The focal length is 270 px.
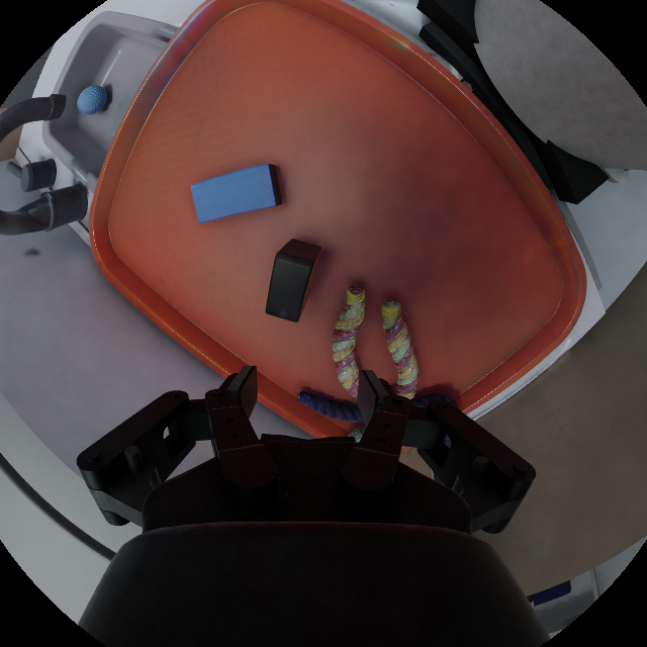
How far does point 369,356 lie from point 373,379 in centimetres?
9.2

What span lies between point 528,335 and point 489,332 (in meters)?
0.044

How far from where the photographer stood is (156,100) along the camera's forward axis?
0.131 metres

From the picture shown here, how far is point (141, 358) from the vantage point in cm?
19.4

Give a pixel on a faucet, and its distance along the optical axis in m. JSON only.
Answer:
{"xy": [69, 198], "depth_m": 0.160}

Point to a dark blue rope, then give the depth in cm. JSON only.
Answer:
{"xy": [339, 408], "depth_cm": 24.5}

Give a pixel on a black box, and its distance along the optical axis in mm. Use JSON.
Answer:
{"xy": [295, 279], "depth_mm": 153}

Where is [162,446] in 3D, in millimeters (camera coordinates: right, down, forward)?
(-58, 44, 77)

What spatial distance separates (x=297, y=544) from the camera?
2.0 cm

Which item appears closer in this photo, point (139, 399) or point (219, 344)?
point (139, 399)

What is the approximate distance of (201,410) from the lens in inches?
3.83

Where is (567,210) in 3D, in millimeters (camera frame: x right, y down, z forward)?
(197, -91, 138)

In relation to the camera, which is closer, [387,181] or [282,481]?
[282,481]

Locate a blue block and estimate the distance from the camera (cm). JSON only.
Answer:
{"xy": [252, 182], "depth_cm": 15.1}

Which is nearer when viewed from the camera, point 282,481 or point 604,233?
point 282,481

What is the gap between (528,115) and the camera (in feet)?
0.294

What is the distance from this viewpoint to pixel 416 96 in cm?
12.2

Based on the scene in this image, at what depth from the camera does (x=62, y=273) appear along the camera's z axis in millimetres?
169

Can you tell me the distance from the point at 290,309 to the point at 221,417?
9.4 centimetres

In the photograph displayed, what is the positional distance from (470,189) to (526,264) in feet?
0.248

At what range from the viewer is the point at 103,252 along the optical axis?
0.196m
